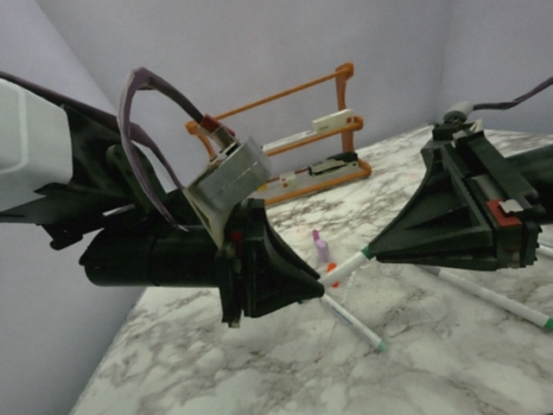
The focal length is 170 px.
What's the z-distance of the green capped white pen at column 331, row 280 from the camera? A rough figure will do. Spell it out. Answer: seven inches
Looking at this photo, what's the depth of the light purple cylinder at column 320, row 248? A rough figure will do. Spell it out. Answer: twelve inches
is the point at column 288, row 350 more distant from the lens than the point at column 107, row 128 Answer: yes
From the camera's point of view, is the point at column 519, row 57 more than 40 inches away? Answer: no
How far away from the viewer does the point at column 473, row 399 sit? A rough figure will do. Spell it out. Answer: six inches
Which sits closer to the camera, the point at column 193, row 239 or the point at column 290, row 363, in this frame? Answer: the point at column 193, row 239
